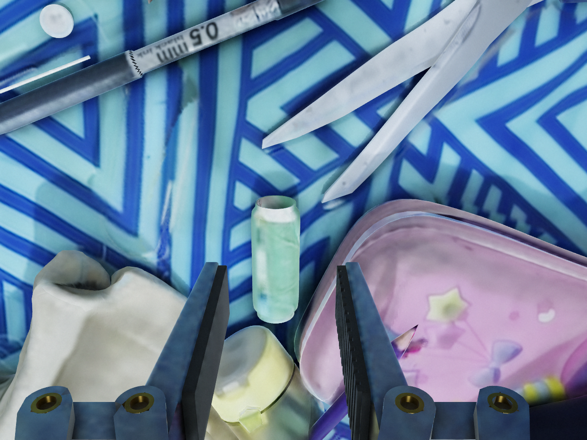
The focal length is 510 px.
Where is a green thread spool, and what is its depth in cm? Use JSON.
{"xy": [283, 281], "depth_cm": 22.7}
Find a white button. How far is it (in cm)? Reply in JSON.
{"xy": [55, 27], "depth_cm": 19.4}
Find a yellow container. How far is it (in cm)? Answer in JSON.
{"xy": [243, 366], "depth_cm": 22.5}
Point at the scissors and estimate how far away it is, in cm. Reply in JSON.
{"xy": [456, 34], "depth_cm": 21.1}
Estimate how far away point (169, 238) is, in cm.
23.5
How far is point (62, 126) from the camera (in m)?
0.210
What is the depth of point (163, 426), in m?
0.101
